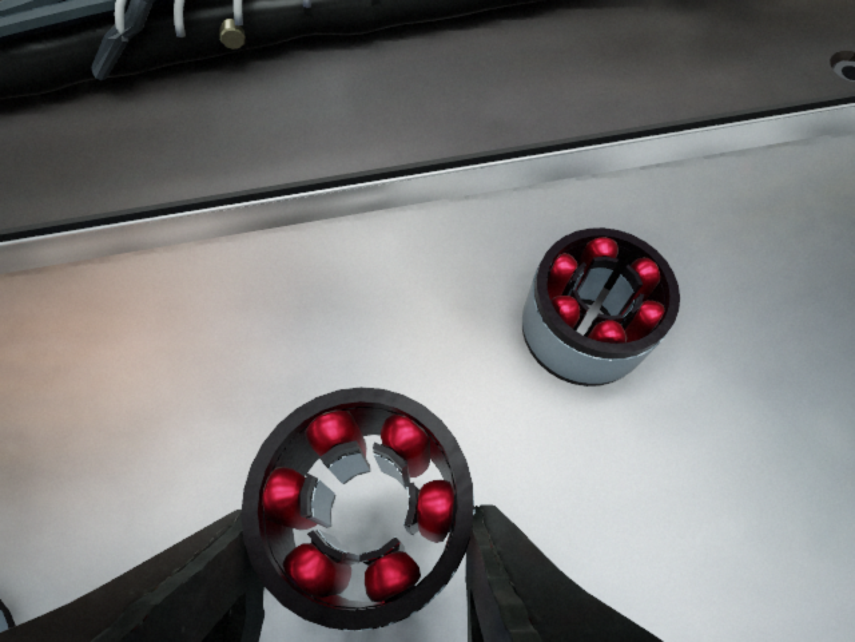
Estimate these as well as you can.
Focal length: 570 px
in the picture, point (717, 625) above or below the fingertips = below
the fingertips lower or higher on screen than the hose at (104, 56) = lower
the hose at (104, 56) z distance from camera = 16cm
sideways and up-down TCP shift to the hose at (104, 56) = left by 8cm and up by 8cm
